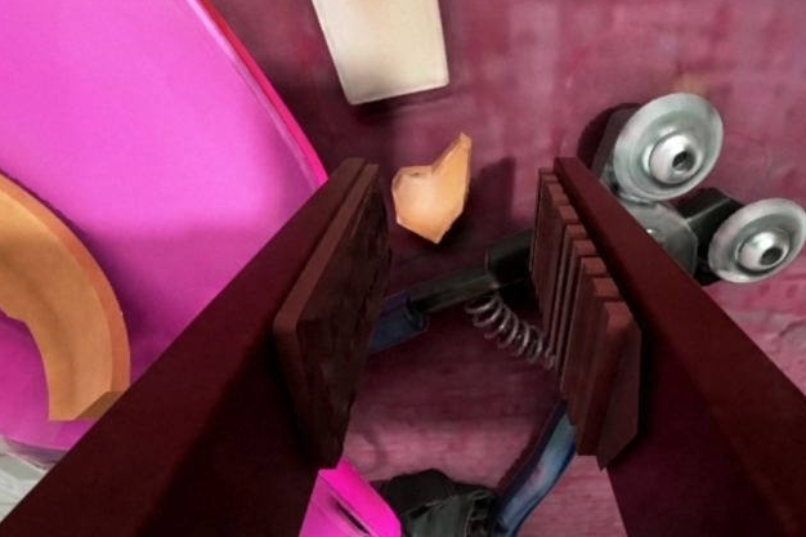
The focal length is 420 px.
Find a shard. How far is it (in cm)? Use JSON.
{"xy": [422, 213], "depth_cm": 10.5}
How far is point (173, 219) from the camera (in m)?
0.108
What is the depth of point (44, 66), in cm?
8.9
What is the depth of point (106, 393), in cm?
9.8
